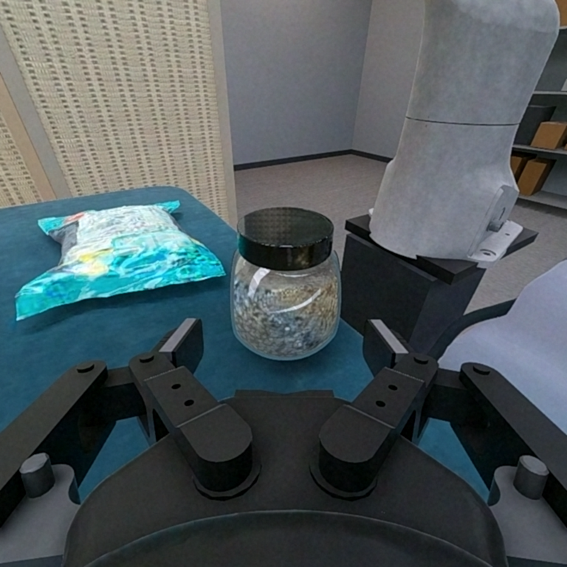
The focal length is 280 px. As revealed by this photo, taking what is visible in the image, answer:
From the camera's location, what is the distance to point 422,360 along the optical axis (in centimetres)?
10.1

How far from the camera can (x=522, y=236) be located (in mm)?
380

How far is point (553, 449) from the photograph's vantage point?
6.6 cm

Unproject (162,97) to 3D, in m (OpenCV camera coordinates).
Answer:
(-0.330, -0.504, 0.767)

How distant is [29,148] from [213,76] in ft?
1.66

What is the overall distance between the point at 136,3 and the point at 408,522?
986 millimetres

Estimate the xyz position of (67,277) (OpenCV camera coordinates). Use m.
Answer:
(-0.196, -0.006, 0.256)

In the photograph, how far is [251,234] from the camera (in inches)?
6.89

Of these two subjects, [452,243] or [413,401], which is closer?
[413,401]

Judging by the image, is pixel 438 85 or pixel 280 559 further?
pixel 438 85

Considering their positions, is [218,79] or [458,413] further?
[218,79]

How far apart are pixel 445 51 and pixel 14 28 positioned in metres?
0.83

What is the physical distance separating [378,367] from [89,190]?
0.93m

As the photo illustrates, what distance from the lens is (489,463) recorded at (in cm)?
8.1

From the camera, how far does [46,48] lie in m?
0.62

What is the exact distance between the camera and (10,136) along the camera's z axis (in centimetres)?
65.8

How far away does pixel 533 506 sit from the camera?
61 millimetres

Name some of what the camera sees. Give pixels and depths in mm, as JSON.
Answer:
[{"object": "teal plastic snack bag", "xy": [139, 262], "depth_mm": 277}]
